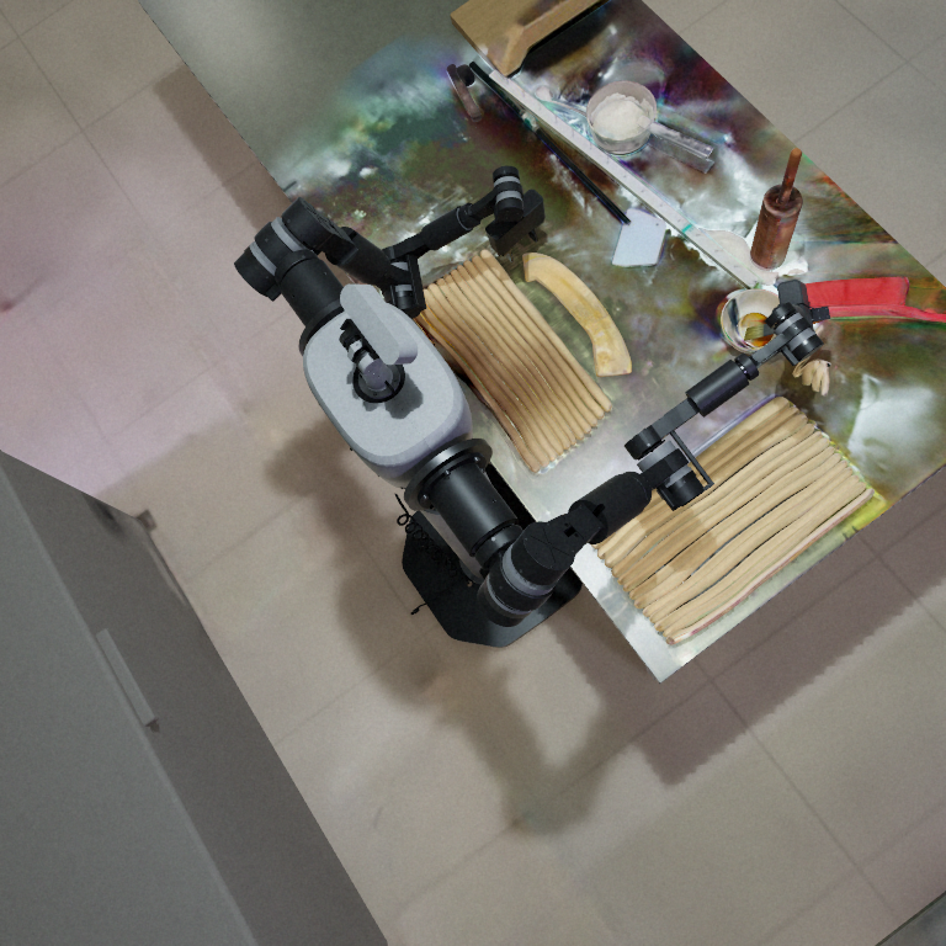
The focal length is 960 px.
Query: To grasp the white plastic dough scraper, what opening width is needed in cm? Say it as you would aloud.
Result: ten centimetres
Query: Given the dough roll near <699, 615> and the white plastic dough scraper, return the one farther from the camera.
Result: the white plastic dough scraper
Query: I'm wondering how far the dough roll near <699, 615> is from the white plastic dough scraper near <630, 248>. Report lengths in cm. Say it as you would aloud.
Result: eighty-nine centimetres
